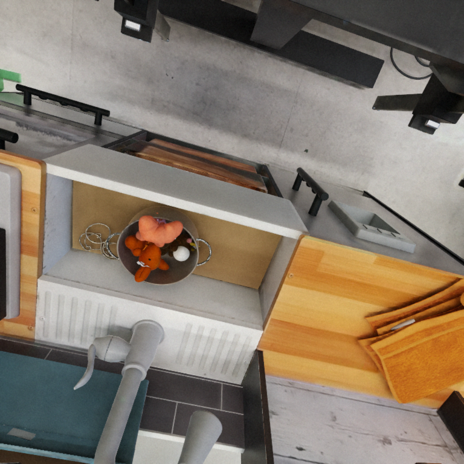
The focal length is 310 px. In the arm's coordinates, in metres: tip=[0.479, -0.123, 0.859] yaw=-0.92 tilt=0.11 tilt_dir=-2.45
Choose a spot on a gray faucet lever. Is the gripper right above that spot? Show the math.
Gray faucet lever: pixel (110, 350)
Going straight down, the gripper lands at: (229, 127)
Gap right in the image ~ -0.151 m
Gap up in the image ~ -0.217 m
Image right, in the arm's axes = (cos(yaw), sin(yaw)) = (cos(-0.92), sin(-0.92)) = (0.606, -0.796)
Image up, in the arm's axes = (-sin(yaw), cos(yaw)) = (0.796, 0.606)
Move = gap right * image right + gap up * image up = -0.151 * (0.606, -0.796) + (-0.217) * (0.796, 0.606) = (-0.264, -0.011) m
New position = tip + move = (0.479, -0.123) + (-0.264, -0.011) = (0.215, -0.134) m
Distance to move = sqrt((-0.264)**2 + (-0.011)**2) = 0.264 m
Lined up (within 0.02 m)? 0.264 >= 0.02, so no
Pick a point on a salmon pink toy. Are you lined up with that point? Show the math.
Salmon pink toy: pixel (163, 231)
Going straight down, the gripper lands at: (229, 127)
Gap right in the image ~ -0.083 m
Gap up in the image ~ -0.075 m
Image right, in the arm's axes = (cos(yaw), sin(yaw)) = (cos(-0.92), sin(-0.92)) = (0.606, -0.796)
Image up, in the arm's axes = (-sin(yaw), cos(yaw)) = (0.796, 0.606)
Move = gap right * image right + gap up * image up = -0.083 * (0.606, -0.796) + (-0.075) * (0.796, 0.606) = (-0.110, 0.021) m
New position = tip + move = (0.479, -0.123) + (-0.110, 0.021) = (0.369, -0.102) m
Distance to move = sqrt((-0.110)**2 + 0.021**2) = 0.112 m
Lined up (within 0.02 m)? 0.112 >= 0.02, so no
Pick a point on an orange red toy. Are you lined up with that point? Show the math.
Orange red toy: pixel (147, 254)
Going straight down, the gripper lands at: (229, 127)
Gap right in the image ~ -0.119 m
Gap up in the image ~ -0.130 m
Image right, in the arm's axes = (cos(yaw), sin(yaw)) = (cos(-0.92), sin(-0.92)) = (0.606, -0.796)
Image up, in the arm's axes = (-sin(yaw), cos(yaw)) = (0.796, 0.606)
Move = gap right * image right + gap up * image up = -0.119 * (0.606, -0.796) + (-0.130) * (0.796, 0.606) = (-0.176, 0.016) m
New position = tip + move = (0.479, -0.123) + (-0.176, 0.016) = (0.303, -0.107) m
Distance to move = sqrt((-0.176)**2 + 0.016**2) = 0.177 m
Lined up (within 0.02 m)? 0.177 >= 0.02, so no
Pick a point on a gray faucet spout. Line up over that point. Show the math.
Gray faucet spout: pixel (119, 411)
Going straight down, the gripper lands at: (229, 127)
Gap right in the image ~ -0.117 m
Gap up in the image ~ -0.228 m
Image right, in the arm's axes = (cos(yaw), sin(yaw)) = (cos(-0.92), sin(-0.92)) = (0.606, -0.796)
Image up, in the arm's axes = (-sin(yaw), cos(yaw)) = (0.796, 0.606)
Move = gap right * image right + gap up * image up = -0.117 * (0.606, -0.796) + (-0.228) * (0.796, 0.606) = (-0.252, -0.045) m
New position = tip + move = (0.479, -0.123) + (-0.252, -0.045) = (0.227, -0.168) m
Distance to move = sqrt((-0.252)**2 + (-0.045)**2) = 0.256 m
Already lined up (within 0.02 m)? 0.256 >= 0.02, so no
